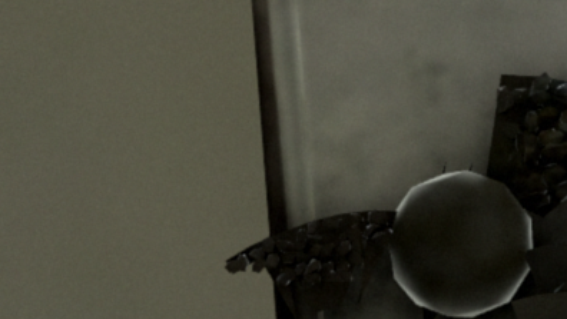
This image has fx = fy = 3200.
Query: For the surface at (149, 87) and the surface at (451, 160), which is farther from the camera? Reply in plain English.
Result: The surface at (149, 87) is further away.
Query: Along the viewing direction, how far away is the surface at (43, 308)? Reply in plain English.
Result: The surface at (43, 308) sits about 1.72 meters away.
Query: I'm checking: the surface at (35, 106) further than 1.1 meters from the camera?
Result: yes
Query: Give me the depth of the surface at (202, 301). Reply in plain English.
Result: 1.72 meters or so.
